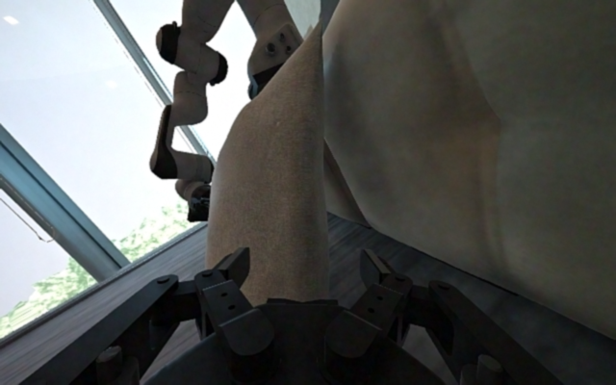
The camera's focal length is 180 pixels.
(1) What's the range from the camera to point <346, 139>? (in centimetres) Roughly is fine. Just the number.
Solution: 24
(2) For this image, determine the depth of point <609, 72>. (in centimetres) Roughly is fine. Just the number.
Solution: 7
(3) Determine the distance from point <608, 64> to point <506, 145>. (in centimetres) Roughly is fine. Just the number.
Solution: 5
(4) Which of point <192, 287> or point <320, 283> is the shorter distance from the camera?
Solution: point <192, 287>
(5) Need depth of point <608, 64> from the camera. (in centimetres) Roughly is fine. Just the number.
Solution: 7
(6) Is distance camera to point <364, 150> smaller than 10cm?
Solution: No
(7) From this vantage point, how far off is point <506, 145>? (in centimetres) Roughly is fine. Just the number.
Solution: 12
